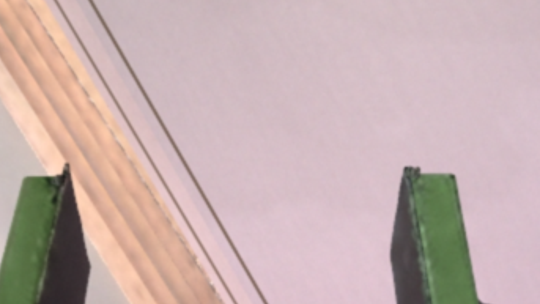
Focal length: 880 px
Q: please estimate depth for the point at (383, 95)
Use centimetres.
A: about 27.4 centimetres
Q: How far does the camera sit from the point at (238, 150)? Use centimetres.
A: about 38.2 centimetres
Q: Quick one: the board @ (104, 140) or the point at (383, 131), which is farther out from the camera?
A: the board @ (104, 140)
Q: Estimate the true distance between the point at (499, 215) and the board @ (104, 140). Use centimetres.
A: about 55.6 centimetres
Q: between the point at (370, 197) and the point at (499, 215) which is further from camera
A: the point at (370, 197)
